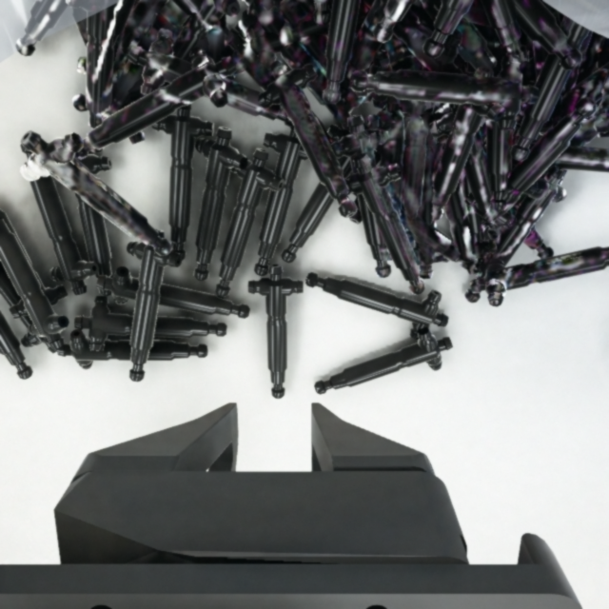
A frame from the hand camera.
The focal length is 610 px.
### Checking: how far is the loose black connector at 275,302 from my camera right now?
23.0 cm, roughly.

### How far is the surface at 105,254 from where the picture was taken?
The surface at 105,254 sits about 22.7 cm away.

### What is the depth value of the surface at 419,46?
It's roughly 18.6 cm from the lens.

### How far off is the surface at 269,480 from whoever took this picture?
11.1 cm from the camera.

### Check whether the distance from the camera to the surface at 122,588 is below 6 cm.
No.

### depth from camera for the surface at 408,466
11.4 cm.

